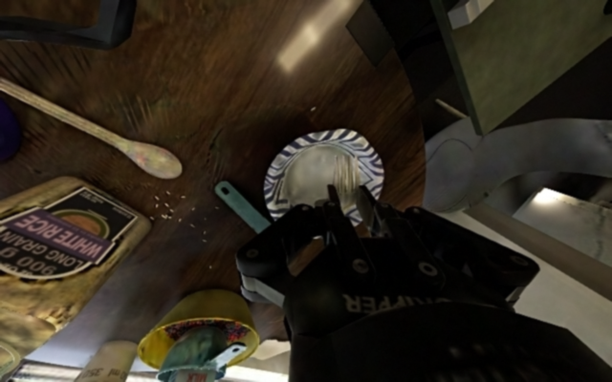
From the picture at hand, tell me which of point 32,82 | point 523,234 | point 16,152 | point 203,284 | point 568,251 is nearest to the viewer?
point 32,82

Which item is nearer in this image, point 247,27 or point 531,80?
point 247,27

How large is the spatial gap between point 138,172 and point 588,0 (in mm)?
1008

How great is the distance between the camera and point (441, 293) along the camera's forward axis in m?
0.065

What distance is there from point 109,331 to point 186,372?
0.699 feet

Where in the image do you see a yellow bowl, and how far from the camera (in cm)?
(154,350), 28.7 cm

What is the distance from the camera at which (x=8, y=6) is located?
133 millimetres

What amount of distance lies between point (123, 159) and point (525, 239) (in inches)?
73.64

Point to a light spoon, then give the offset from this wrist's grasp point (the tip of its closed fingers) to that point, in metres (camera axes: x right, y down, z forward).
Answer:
(170, 169), offset (-0.190, -0.028, 0.032)

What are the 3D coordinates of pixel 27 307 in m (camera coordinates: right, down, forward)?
(-0.191, 0.080, 0.122)

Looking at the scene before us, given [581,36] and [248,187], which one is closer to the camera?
[248,187]

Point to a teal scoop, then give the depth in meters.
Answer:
(260, 222), 0.237 meters

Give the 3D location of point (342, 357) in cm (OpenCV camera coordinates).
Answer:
(0.7, 3.3, 3.5)

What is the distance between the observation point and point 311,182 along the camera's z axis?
9.78 inches

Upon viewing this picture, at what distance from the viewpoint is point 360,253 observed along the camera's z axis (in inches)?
2.95

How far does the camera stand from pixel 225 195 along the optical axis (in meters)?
0.226

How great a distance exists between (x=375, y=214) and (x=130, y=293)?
0.401 metres

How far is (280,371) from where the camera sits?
104.7cm

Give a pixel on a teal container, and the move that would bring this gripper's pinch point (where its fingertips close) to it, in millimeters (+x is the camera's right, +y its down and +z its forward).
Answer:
(205, 341), offset (-185, 217, 92)

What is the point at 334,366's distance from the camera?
0.115 ft

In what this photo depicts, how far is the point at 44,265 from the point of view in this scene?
0.450ft
